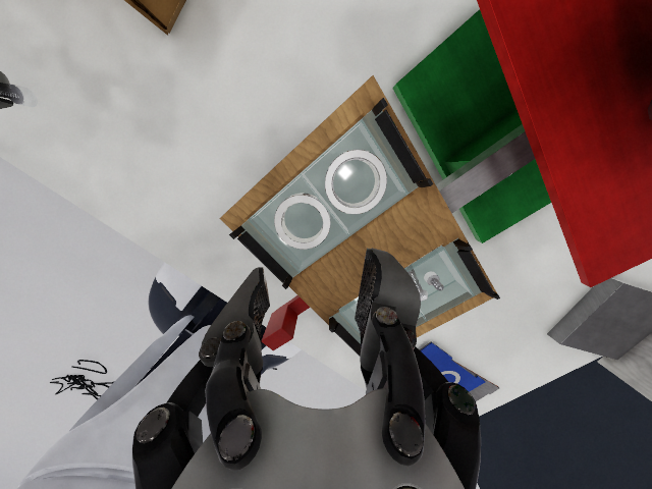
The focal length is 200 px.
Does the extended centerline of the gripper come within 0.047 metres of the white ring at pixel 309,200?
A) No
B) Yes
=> B) Yes
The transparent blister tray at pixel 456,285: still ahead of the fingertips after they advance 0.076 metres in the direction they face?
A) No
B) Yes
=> A) No
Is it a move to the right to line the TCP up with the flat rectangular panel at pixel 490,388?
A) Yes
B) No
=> A) Yes
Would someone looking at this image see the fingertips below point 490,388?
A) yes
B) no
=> B) no
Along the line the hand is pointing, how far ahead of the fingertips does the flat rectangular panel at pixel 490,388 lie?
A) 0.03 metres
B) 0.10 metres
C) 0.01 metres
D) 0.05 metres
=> A) 0.03 metres
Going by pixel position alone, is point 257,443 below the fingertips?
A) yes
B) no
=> A) yes
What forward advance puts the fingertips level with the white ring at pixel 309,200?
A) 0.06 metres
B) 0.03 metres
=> A) 0.06 metres
